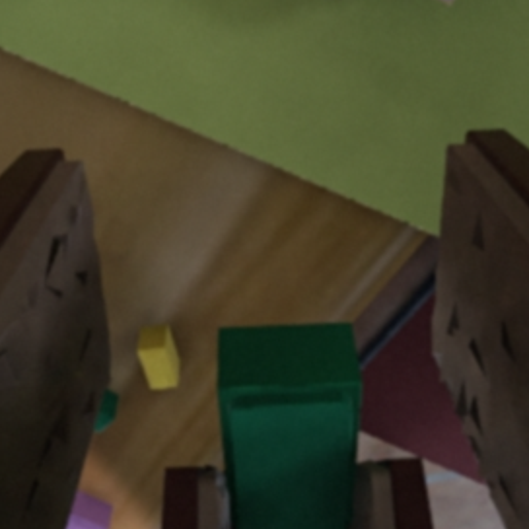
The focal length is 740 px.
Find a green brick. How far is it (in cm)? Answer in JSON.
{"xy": [302, 494], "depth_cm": 8.9}
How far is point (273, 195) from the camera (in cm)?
19.1
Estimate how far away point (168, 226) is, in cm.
19.6
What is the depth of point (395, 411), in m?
0.611
